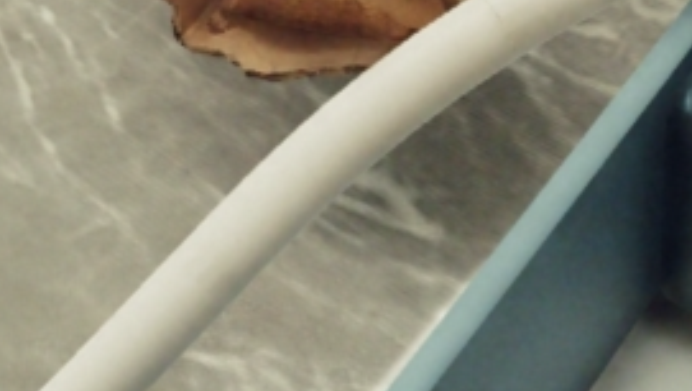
Q1. I want to know how far pixel column 6, row 21 is from pixel column 144, row 169.
a: 4.0 centimeters
b: 7.5 centimeters
A1. b

Q2. How much greater is the camera distance to pixel column 144, row 169 than to pixel column 542, row 389?
a: 13.5 centimeters
b: 24.3 centimeters
A2. b

Q3. Where along the depth axis is pixel column 233, row 323, counting from the camera?
a: 61.9 centimeters
b: 23.2 centimeters
c: 101.2 centimeters
d: 37.9 centimeters
A3. d

Q4. Taking 90 centimeters as the threshold, is pixel column 220, row 351 beyond it from the camera?
a: No
b: Yes
A4. a

Q5. How far away does pixel column 60, row 356 sit from the point where this was shot?
a: 54.0 centimeters
b: 18.6 centimeters
c: 26.6 centimeters
d: 37.9 centimeters
A5. d

Q6. Tell me if pixel column 6, row 21 is farther away than pixel column 547, row 205.
a: Yes
b: No
A6. a

Q7. Not the pixel distance, the real one: how far is pixel column 220, row 351 from pixel column 60, row 356?
a: 8.4 centimeters
b: 3.8 centimeters
A7. b

Q8. distance from pixel column 233, row 323 to pixel column 542, row 389?
a: 10.0 centimeters
b: 21.3 centimeters
A8. b

